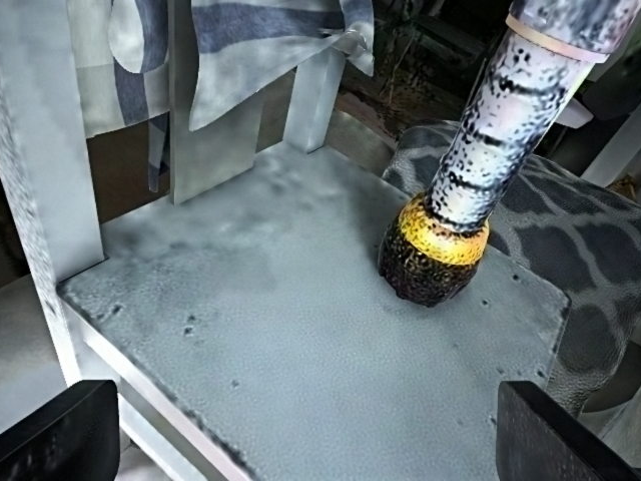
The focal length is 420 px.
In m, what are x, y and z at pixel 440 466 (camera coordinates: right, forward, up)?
(0.062, 0.216, -0.116)

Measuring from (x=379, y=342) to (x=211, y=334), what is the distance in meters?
0.101

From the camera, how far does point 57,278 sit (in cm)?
23.9

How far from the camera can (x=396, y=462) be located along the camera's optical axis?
0.213m

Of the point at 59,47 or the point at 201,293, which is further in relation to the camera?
the point at 201,293

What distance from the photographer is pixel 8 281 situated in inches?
41.39

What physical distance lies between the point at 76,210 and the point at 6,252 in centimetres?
111.8

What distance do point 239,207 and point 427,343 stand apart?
16.6cm

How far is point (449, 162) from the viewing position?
243 millimetres

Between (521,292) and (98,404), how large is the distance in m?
0.318

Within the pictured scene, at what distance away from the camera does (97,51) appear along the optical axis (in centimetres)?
21.6

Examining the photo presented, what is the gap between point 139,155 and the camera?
5.141 ft

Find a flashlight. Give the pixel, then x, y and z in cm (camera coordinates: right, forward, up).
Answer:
(483,154), at (8.7, 22.4, 4.6)

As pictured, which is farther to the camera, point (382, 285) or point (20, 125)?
point (382, 285)

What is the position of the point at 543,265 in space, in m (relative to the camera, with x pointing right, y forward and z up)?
(0.250, 0.468, -0.028)

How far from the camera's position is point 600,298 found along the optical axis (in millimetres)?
477

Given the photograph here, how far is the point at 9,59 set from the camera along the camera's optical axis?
161 millimetres
